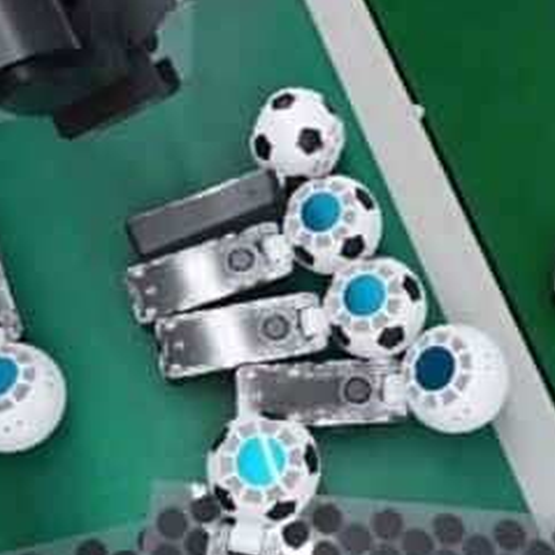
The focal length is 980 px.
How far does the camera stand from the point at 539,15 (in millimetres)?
755

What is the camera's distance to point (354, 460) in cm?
62.2

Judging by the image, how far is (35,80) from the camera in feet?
1.465

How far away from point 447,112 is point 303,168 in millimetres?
137

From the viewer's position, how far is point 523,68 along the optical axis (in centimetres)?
73.6

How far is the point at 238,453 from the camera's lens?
557 millimetres

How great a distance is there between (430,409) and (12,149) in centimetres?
36.1

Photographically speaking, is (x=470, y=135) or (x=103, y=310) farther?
(x=470, y=135)

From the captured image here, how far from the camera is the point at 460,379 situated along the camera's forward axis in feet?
1.871

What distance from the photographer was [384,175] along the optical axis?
702mm

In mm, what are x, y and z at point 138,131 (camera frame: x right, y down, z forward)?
(-102, -107, 725)

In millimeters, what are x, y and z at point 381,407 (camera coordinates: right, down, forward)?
(65, 81, 607)

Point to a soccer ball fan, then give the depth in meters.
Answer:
(291,147), 0.648 meters

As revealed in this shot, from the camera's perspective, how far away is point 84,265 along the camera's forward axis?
0.684 meters

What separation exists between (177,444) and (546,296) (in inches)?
10.51

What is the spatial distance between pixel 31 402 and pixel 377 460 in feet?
0.703

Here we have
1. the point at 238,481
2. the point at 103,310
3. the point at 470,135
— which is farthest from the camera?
the point at 470,135
